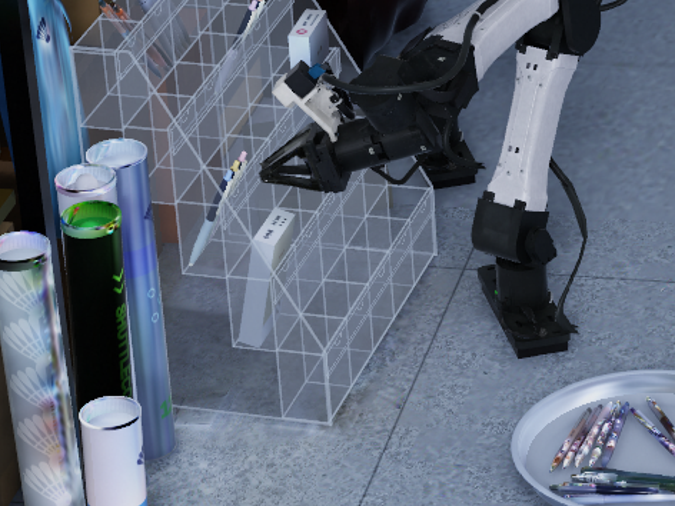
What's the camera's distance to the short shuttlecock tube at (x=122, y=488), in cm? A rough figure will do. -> Roughly 393 cm.
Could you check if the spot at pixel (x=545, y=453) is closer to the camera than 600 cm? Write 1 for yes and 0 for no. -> 1
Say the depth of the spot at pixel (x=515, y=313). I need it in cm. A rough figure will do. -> Roughly 446 cm.
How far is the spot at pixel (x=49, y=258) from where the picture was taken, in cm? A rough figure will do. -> Roughly 391 cm.
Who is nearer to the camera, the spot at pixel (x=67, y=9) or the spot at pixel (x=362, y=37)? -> The spot at pixel (x=67, y=9).
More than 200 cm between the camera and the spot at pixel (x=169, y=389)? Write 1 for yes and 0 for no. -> 1
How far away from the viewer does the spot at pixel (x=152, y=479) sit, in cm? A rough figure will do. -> Roughly 423 cm.
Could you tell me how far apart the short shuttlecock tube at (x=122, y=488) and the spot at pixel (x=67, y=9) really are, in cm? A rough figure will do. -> Roughly 70 cm.
